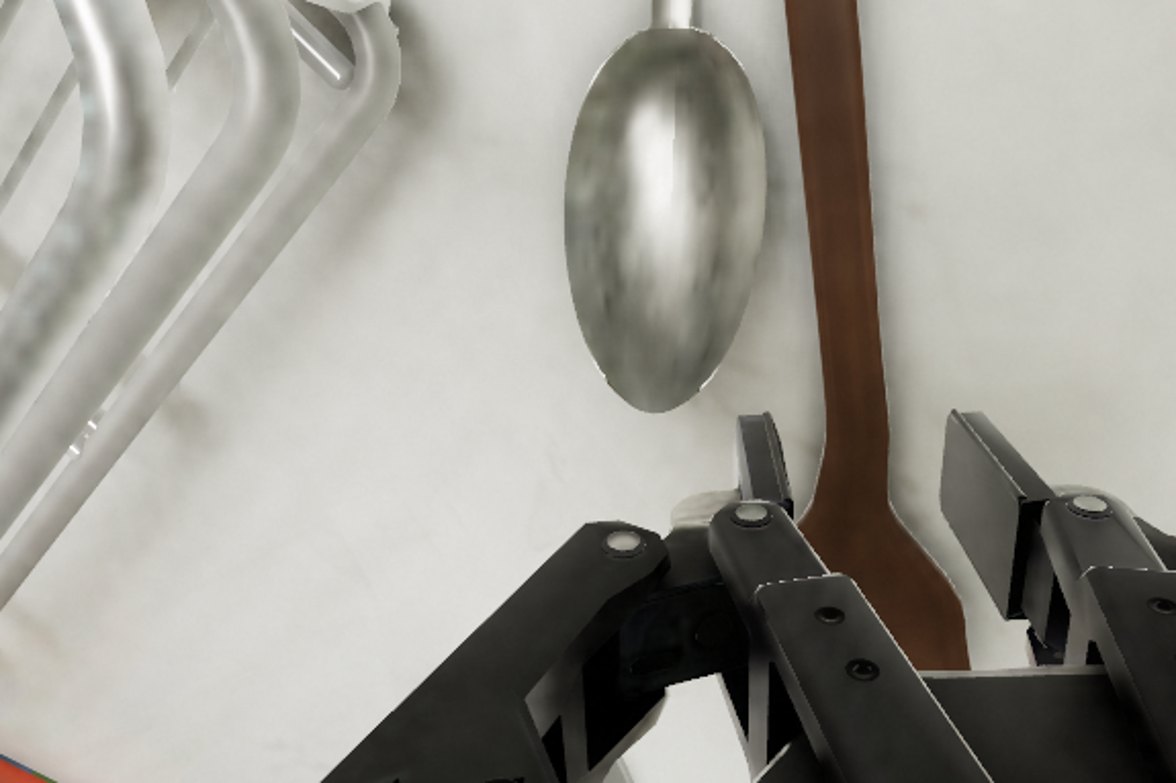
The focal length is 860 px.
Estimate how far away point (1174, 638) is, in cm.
8.8
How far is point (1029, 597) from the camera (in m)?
0.13
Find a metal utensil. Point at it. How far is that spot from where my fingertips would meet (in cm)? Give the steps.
Where the fingertips would meet: at (852, 457), depth ≈ 16.9 cm
Metal utensil: at (639, 291), depth ≈ 20.9 cm
Forward = object depth − fingertip depth = 20.9 − 16.9 = 4.0 cm
Right of the fingertips ≈ -4.3 cm
Down from the fingertips ≈ -3.6 cm
Straight-line distance = √(forward² + right² + down²) = √(4.0² + (-4.3)² + (-3.6)²) = 6.9 cm
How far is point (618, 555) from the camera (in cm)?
11.4
